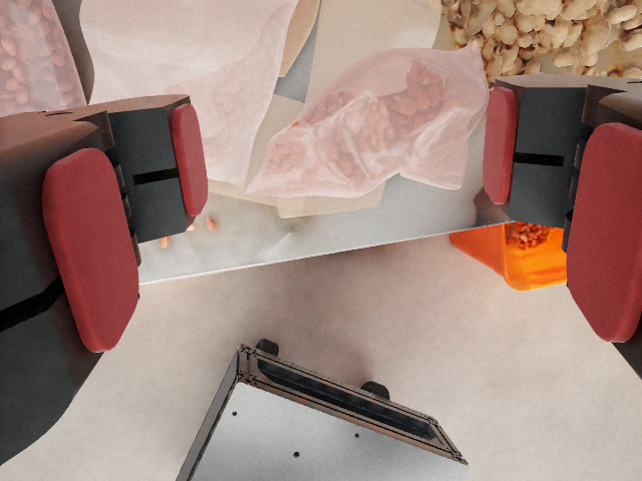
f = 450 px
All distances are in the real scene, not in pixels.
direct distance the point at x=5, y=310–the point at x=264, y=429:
0.853 m
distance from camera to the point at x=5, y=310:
0.067 m
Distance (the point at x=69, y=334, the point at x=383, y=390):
1.224 m
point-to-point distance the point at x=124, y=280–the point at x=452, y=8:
0.426 m
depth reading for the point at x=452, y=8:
0.417 m
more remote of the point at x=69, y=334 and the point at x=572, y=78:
The point at x=572, y=78
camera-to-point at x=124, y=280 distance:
0.090 m
